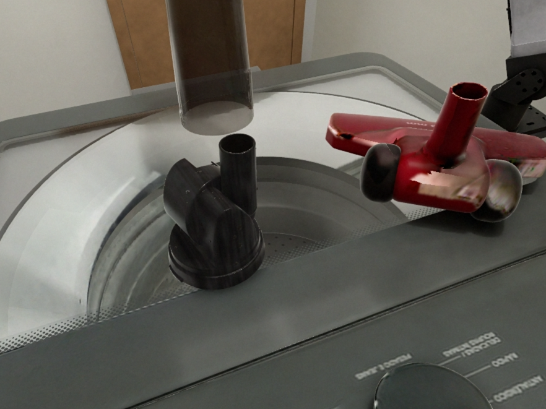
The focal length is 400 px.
- I want to know how far the surface at (320, 273) is from the camera.
- 34.3cm
- Say how far the surface at (358, 265) is from the smoky plastic container at (212, 100).
- 26.2cm
- Which lies at the greater depth: the smoky plastic container at (212, 100) or the surface at (24, 399)?
- The smoky plastic container at (212, 100)
- Estimate how far from the lens the surface at (515, 97) is.
- 60.8cm
- Please give distance of the surface at (467, 354) from the surface at (24, 399).
- 30.5cm
- Is it the case that the surface at (358, 265) is closer to the camera than the surface at (467, 354)?
- No
- What's the distance from my viewpoint to the surface at (336, 138)?
- 43.7cm
